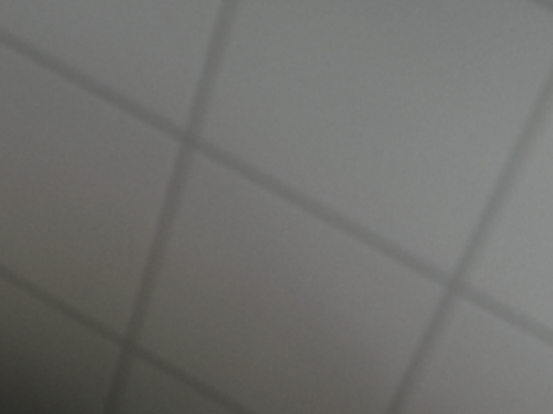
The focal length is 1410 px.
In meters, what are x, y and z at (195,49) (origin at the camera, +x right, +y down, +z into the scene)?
(-0.078, -0.150, 1.360)

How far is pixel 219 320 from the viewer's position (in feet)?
4.953

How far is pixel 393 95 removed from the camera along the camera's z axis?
1285mm

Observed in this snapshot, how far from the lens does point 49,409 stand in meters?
1.704

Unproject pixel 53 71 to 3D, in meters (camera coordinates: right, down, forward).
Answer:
(-0.228, -0.138, 1.453)

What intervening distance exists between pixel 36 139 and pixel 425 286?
0.450 meters

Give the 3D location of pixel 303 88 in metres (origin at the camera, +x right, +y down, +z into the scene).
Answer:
(0.025, -0.110, 1.325)

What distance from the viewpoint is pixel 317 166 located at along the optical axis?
1359 mm

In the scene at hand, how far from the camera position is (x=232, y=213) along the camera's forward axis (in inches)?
56.42

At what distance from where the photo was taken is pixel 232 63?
1.348 metres

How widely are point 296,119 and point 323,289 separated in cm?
18.8

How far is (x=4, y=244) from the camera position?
1.604m

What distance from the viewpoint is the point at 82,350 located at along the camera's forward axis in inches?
64.13

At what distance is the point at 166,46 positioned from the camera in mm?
1374
